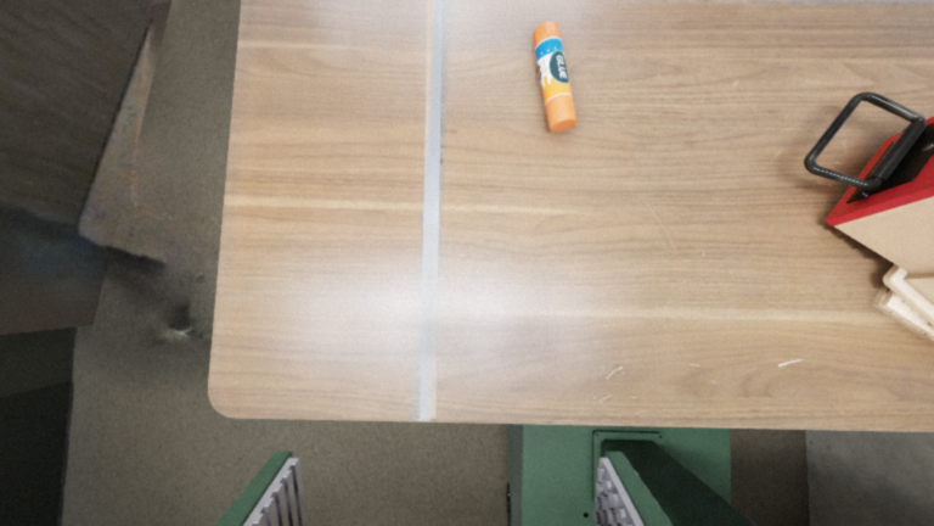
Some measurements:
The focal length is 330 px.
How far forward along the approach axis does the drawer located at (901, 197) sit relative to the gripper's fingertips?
179 mm
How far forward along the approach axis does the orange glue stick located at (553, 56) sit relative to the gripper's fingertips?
268 mm
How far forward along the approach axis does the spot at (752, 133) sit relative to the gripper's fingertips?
278 mm
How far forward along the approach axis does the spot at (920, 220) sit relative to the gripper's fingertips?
181 mm
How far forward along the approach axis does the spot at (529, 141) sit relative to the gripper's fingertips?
274 mm
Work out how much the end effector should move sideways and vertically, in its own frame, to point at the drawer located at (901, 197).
Right 363 mm, then up 83 mm
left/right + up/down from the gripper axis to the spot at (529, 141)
Right 72 mm, then up 141 mm
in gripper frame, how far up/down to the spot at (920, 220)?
Up 64 mm
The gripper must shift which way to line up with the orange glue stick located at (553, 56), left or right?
Right
